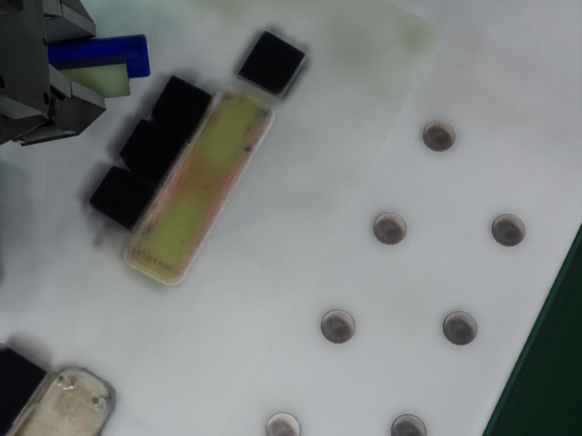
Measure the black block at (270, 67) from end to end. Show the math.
Actual size ≈ 2.8 cm
Edges: (257, 88), (286, 42)
Size in the image = sqrt((286 - 257)^2 + (88 - 42)^2) = 54 px
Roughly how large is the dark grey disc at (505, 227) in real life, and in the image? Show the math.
Actual size ≈ 1.5 cm
Edges: (494, 220), (522, 239)
Size in the image = sqrt((522 - 494)^2 + (239 - 220)^2) = 34 px
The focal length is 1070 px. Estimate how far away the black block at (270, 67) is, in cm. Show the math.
Distance from the camera = focal length * actual size / size in the image = 1070 * 2.8 / 54 = 55.5 cm
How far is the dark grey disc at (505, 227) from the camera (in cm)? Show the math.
Distance from the camera = focal length * actual size / size in the image = 1070 * 1.5 / 34 = 47.2 cm
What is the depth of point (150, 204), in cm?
49.5
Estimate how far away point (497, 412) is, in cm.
47.8
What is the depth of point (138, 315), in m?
0.48
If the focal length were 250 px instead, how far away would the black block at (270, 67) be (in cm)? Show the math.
Distance from the camera = focal length * actual size / size in the image = 250 * 2.8 / 54 = 13.0 cm
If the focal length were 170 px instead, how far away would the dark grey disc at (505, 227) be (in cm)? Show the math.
Distance from the camera = focal length * actual size / size in the image = 170 * 1.5 / 34 = 7.5 cm
